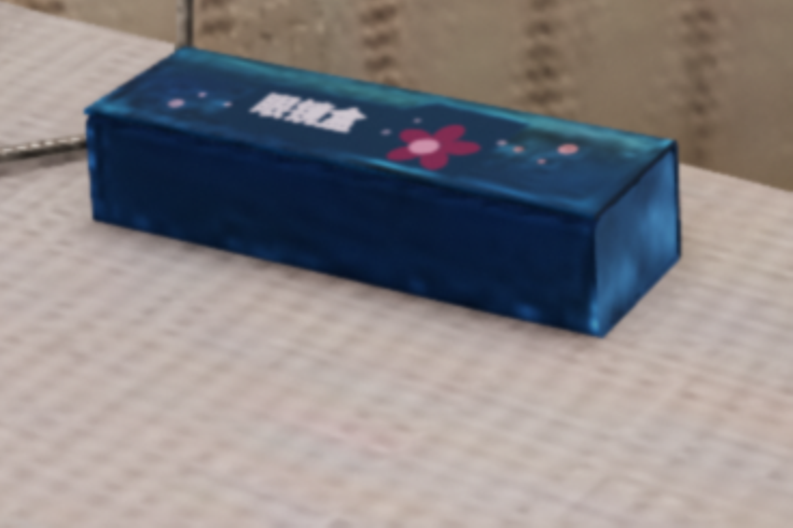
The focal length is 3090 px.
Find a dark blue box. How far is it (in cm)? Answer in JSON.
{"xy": [283, 132], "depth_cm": 89.5}
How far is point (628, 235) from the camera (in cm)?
85.8
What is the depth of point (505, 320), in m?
0.86
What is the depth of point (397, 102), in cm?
91.3
